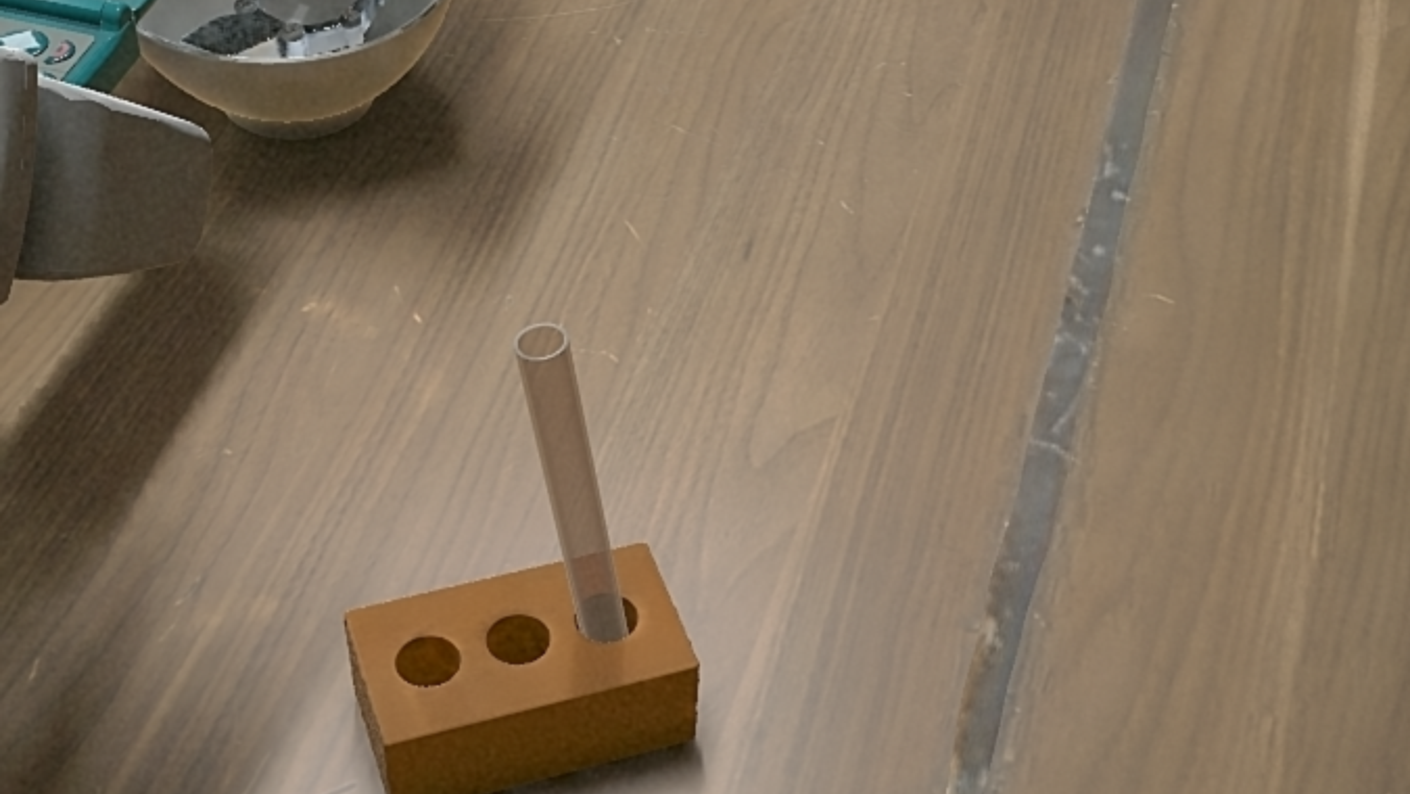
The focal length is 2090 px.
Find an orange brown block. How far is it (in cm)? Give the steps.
Position in the image: (454, 650)
Edges: (361, 717), (684, 631)
Size in pixels = sqrt((684 - 361)^2 + (717 - 631)^2) = 334 px
Actual size: about 10.2 cm
Depth = focal length * actual size / size in pixels = 2090 * 10.2 / 334 = 63.8 cm
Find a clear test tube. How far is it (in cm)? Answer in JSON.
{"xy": [562, 448], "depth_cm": 58.7}
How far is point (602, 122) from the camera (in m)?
0.877
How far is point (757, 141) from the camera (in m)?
0.876
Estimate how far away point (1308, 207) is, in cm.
87.3
